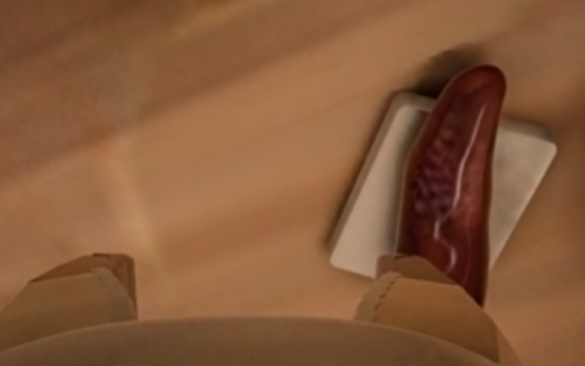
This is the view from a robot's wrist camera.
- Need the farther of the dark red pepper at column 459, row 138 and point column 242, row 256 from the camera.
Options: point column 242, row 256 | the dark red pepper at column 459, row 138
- point column 242, row 256
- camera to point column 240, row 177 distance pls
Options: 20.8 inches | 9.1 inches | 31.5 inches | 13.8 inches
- 13.8 inches
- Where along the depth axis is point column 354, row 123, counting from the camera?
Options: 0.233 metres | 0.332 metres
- 0.332 metres
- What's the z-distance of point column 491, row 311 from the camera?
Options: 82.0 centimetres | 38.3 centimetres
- 38.3 centimetres
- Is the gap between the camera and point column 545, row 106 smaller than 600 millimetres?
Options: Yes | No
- Yes
